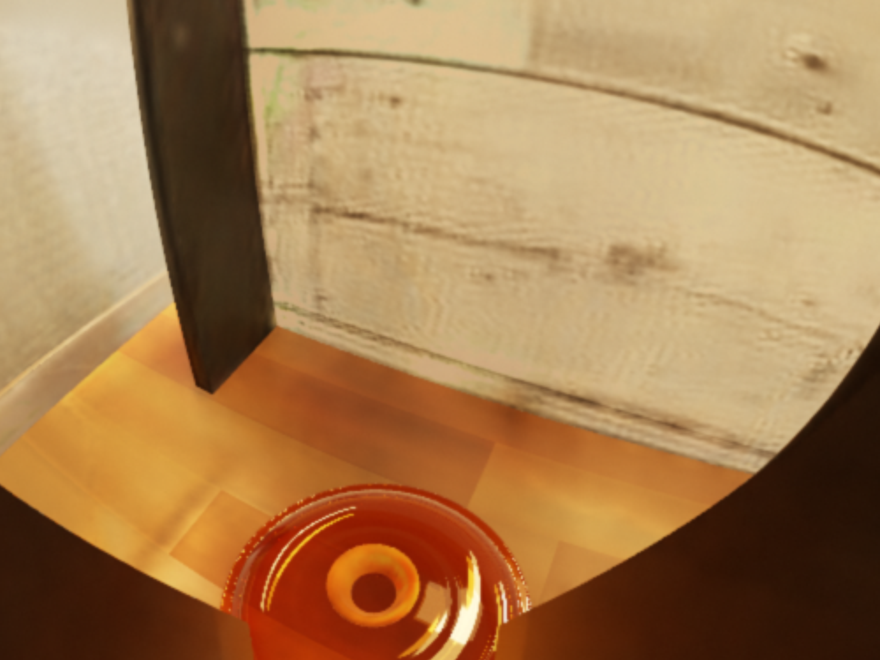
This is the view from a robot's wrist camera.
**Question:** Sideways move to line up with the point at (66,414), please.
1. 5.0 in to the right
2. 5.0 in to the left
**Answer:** 2.

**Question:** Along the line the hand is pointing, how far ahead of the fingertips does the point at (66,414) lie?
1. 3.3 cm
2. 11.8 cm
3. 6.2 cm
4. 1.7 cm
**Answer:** 2.

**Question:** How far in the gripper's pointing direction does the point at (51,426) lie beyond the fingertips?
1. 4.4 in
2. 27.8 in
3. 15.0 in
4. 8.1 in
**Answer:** 1.

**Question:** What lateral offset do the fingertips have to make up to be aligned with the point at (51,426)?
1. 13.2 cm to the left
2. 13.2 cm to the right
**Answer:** 1.

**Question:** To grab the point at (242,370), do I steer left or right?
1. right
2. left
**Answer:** 2.

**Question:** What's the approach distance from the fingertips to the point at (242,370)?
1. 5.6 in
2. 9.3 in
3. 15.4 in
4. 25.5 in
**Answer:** 1.

